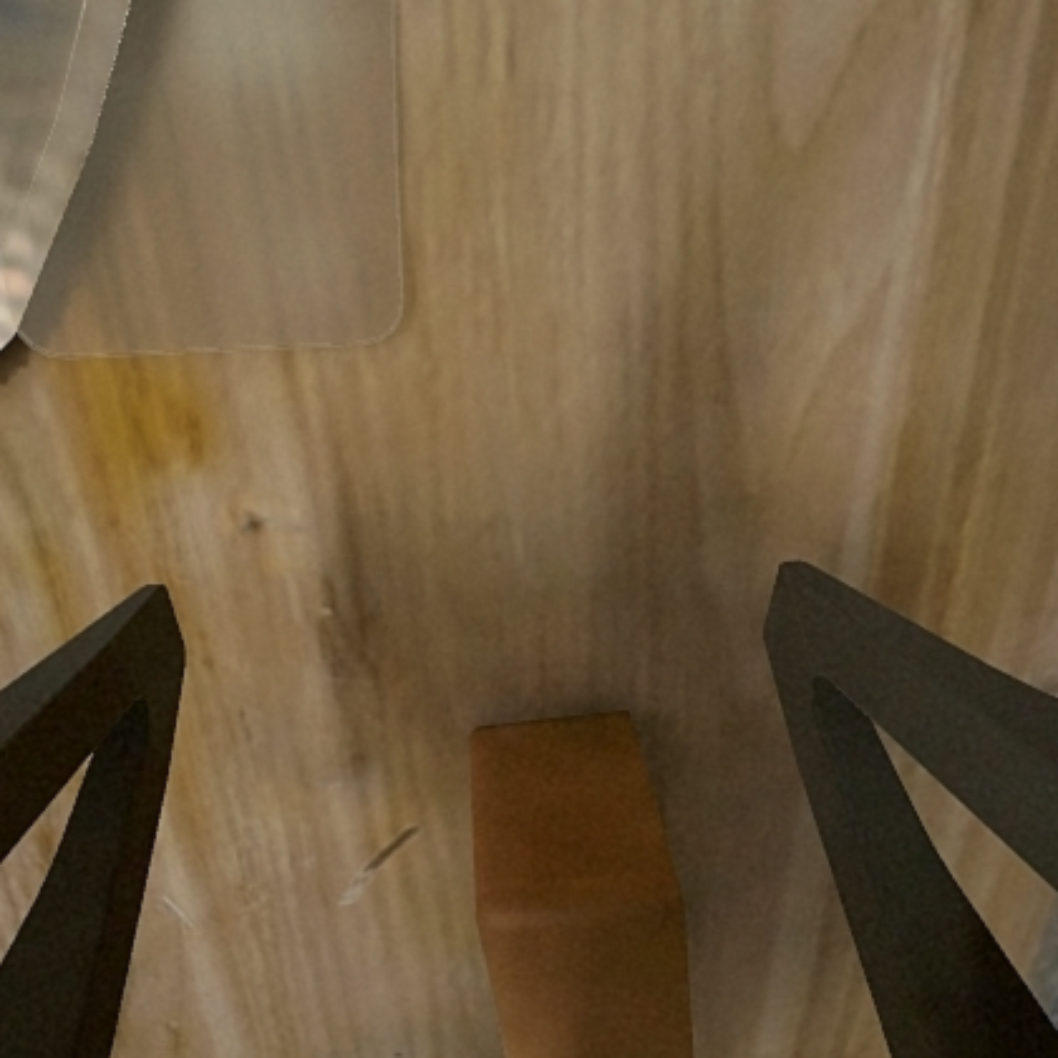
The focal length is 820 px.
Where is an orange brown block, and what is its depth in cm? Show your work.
Location: (603, 923)
Endpoints: (473, 901), (680, 884)
Span in the image = √((680 − 473)² + (901 − 884)²) = 208 px
Physical span ≈ 4.0 cm
Distance from the camera = focal length × physical span ÷ span in the image = 820 × 4.0 ÷ 208 = 15.8 cm
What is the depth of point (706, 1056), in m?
0.27
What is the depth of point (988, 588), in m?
0.19
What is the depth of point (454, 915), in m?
0.24
